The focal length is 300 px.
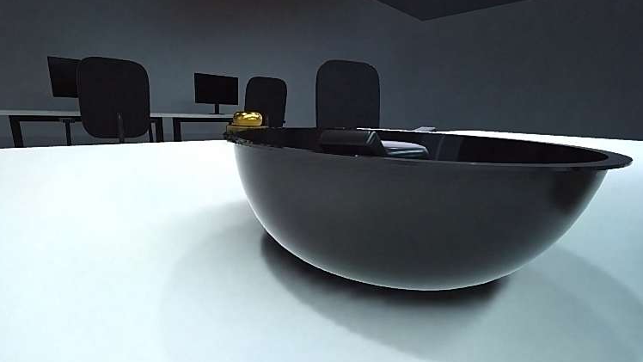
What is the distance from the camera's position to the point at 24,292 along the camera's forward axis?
6.9cm

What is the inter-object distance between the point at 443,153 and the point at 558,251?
0.059 meters

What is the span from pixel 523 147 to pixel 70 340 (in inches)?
6.24

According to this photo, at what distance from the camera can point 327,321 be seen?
0.074 meters

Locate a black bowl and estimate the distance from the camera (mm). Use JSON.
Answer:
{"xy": [347, 225], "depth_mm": 68}

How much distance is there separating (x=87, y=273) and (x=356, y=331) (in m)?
0.081

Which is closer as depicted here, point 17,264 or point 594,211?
point 17,264

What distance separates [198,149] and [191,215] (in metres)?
0.252

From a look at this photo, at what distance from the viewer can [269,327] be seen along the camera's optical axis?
0.069 m

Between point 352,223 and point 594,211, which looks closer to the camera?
point 352,223

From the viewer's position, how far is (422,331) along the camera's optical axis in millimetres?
74

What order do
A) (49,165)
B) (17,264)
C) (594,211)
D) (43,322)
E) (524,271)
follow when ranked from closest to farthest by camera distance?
(43,322)
(17,264)
(524,271)
(594,211)
(49,165)

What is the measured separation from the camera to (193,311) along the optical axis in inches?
2.77

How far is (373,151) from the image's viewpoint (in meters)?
0.060

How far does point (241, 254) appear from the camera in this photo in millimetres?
102

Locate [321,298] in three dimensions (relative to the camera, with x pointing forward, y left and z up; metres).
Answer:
(0.082, 0.001, -0.033)

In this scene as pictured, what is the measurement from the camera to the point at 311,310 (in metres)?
0.077

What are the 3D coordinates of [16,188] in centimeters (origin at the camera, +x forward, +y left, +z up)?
(15.2, 18.4, -0.5)
